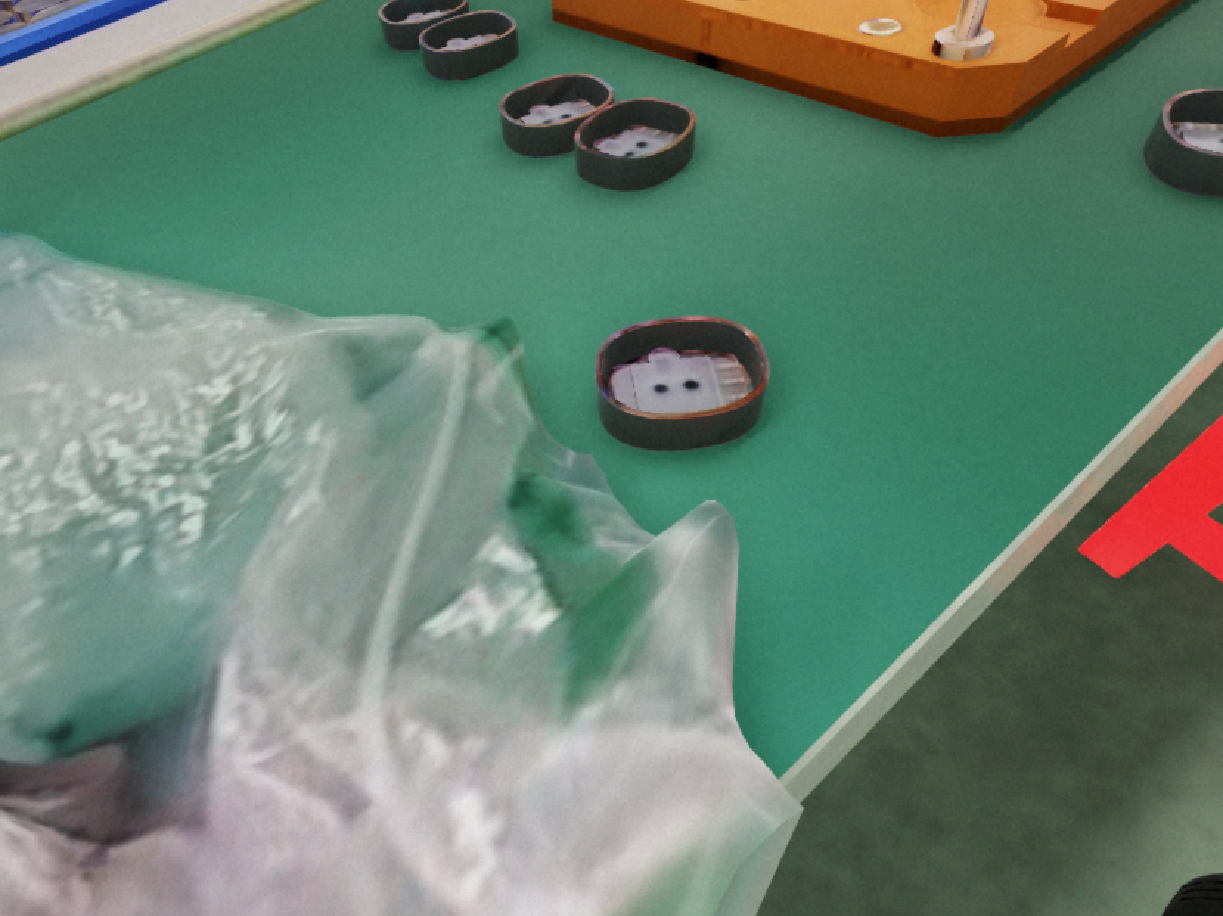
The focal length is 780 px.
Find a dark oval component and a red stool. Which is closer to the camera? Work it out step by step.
Dark oval component: at (704, 404), depth ≈ 13.2 cm
Red stool: at (1175, 494), depth ≈ 80.7 cm
Depths: 13.2 < 80.7
Closer to the camera: dark oval component
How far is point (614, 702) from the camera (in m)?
0.078
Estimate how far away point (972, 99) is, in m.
0.170
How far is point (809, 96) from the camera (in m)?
0.195
